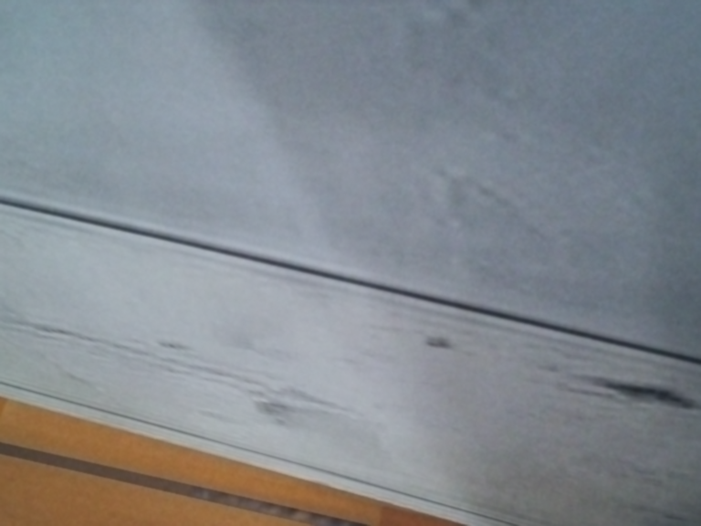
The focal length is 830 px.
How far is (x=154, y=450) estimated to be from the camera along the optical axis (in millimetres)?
228

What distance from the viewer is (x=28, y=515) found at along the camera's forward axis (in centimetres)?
22.1

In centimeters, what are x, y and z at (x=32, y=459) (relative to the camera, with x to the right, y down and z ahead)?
(-8.8, 5.4, 22.9)

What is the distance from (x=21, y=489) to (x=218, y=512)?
55mm

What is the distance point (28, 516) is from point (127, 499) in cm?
2.7

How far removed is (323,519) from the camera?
0.215 m

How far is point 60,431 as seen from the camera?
0.233 metres

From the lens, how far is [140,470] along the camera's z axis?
225mm

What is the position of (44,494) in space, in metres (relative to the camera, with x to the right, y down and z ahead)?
(-0.083, 0.063, 0.224)

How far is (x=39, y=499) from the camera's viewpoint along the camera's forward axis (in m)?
0.223

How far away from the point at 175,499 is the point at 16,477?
0.150 feet

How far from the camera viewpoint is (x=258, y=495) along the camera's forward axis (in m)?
0.219

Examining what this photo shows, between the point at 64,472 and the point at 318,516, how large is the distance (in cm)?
7.1

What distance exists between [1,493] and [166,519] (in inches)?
1.86

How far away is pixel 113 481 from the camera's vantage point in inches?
8.82

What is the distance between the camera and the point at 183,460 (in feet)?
0.740

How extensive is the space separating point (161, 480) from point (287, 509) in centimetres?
3.6

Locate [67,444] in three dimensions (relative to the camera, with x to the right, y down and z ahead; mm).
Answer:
(-79, 51, 230)
